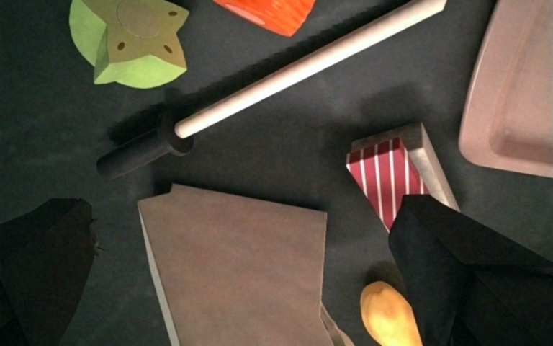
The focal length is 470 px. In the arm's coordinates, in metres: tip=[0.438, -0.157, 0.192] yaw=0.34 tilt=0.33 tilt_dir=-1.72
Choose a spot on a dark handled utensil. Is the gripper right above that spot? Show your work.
Dark handled utensil: pixel (119, 159)
Where the gripper would land: (302, 7)
Gap right in the picture ~ -0.093 m
Gap up in the picture ~ -0.095 m
Picture right, in the arm's axes = (cos(yaw), sin(yaw)) = (cos(0.34), sin(0.34)) = (0.943, 0.333)
Picture up, in the arm's axes = (-sin(yaw), cos(yaw)) = (-0.333, 0.943)
Move = gap right * picture right + gap up * picture up = -0.093 * (0.943, 0.333) + (-0.095) * (-0.333, 0.943) = (-0.056, -0.121) m
Goal = tip + move = (0.438, -0.157) + (-0.056, -0.121) = (0.382, -0.278) m
Distance to move = sqrt((-0.056)**2 + (-0.121)**2) = 0.133 m
Lined up (within 0.02 m)? 0.133 >= 0.02, so no
